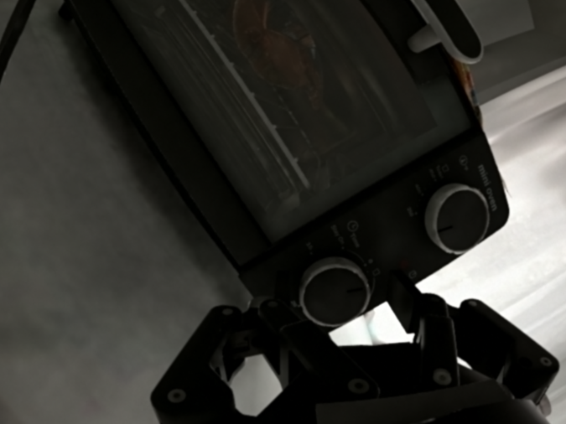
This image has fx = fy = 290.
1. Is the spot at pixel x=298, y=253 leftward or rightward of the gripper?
left
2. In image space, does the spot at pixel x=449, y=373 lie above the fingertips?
no
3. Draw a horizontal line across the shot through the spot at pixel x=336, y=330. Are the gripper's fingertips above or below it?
above
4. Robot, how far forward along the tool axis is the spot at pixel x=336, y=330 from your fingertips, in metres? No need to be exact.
0.17 m
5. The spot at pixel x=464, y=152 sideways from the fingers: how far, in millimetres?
right: 81 mm
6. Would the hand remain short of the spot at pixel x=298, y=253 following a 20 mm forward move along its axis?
no
